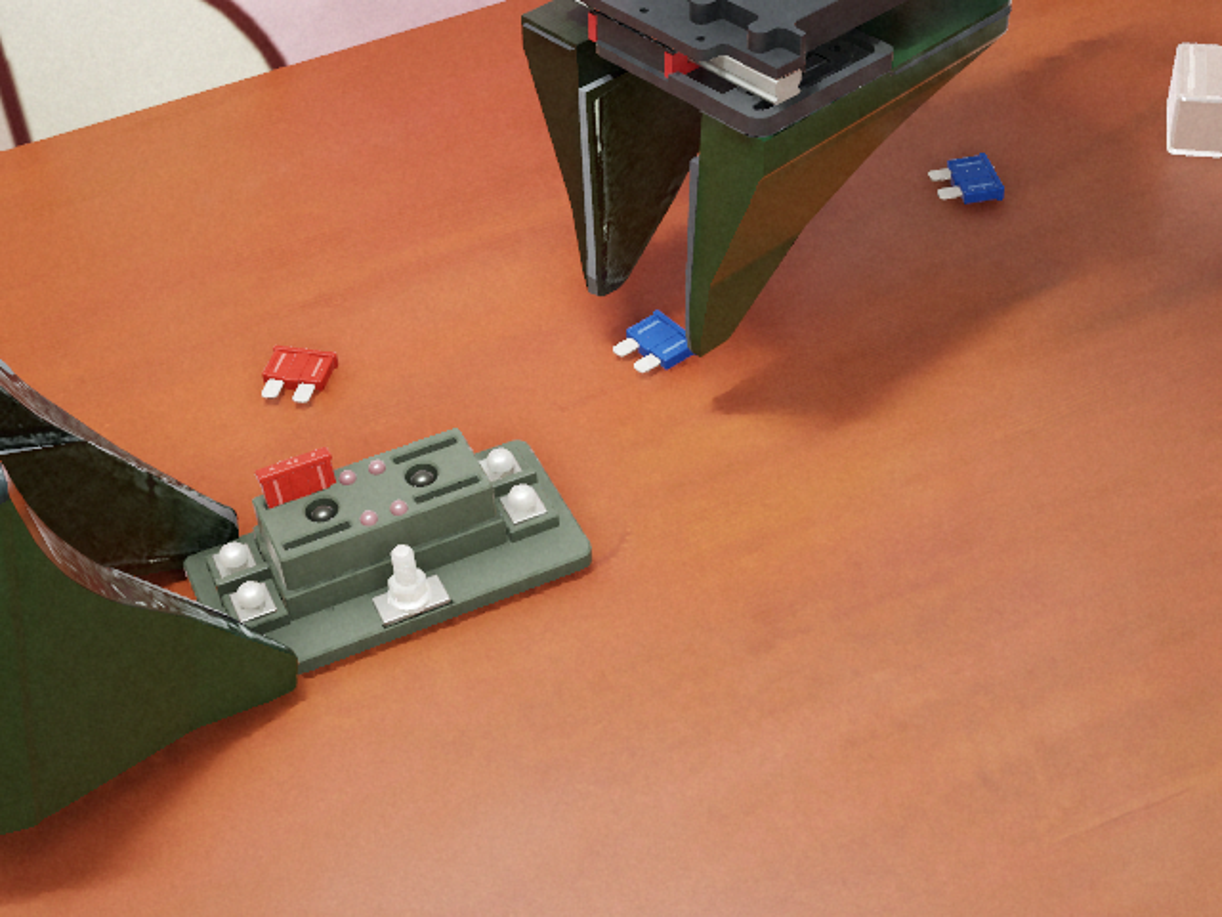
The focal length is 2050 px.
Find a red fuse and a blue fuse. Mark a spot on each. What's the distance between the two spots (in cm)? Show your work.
Red fuse: at (304, 375), depth ≈ 58.8 cm
Blue fuse: at (657, 329), depth ≈ 59.3 cm
Gap across the image ≈ 10.3 cm
Depth gap = 59.3 - 58.8 = 0.5 cm
Distance = √(gap across the image² + depth gap²) = √(10.3² + 0.5²) = 10.3 cm
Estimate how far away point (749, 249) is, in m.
0.537
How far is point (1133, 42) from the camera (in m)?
0.692
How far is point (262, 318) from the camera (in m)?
0.614
